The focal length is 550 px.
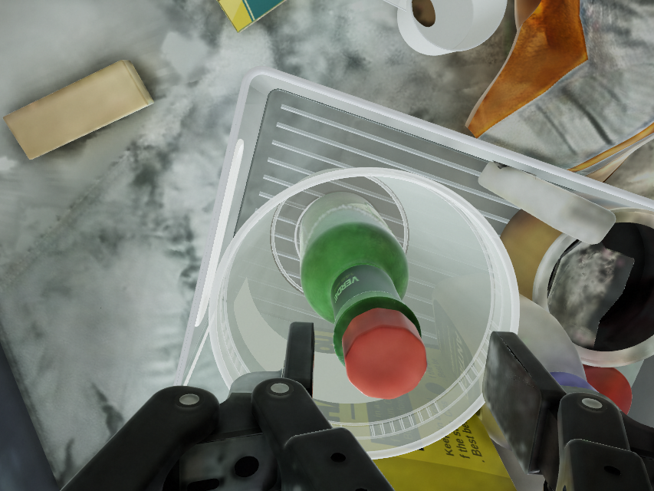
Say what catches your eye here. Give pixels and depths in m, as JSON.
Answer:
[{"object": "wooden block", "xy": [116, 85], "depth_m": 0.296}, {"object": "white bar", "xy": [530, 188], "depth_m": 0.273}]

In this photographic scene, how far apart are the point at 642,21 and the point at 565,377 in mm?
154

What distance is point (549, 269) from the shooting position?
0.929ft

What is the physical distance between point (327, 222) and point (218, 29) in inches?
5.37

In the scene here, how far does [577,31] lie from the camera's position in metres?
0.263

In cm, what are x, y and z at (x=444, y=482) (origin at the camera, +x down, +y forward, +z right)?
(9.2, 21.6, 4.5)

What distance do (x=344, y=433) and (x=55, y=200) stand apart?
0.290 meters

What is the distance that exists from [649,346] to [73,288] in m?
0.330

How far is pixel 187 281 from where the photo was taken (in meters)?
0.342

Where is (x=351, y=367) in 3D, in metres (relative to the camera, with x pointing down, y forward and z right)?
(0.035, 0.159, 0.007)

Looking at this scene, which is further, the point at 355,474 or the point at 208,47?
the point at 208,47

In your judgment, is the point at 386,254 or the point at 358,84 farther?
the point at 358,84

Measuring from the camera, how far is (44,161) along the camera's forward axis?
0.320 metres

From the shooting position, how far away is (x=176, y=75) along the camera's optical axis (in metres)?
0.312

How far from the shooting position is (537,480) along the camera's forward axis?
0.241 m

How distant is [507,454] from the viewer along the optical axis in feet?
0.842

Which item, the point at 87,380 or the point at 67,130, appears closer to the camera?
the point at 67,130

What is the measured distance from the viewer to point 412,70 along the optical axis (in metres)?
0.318
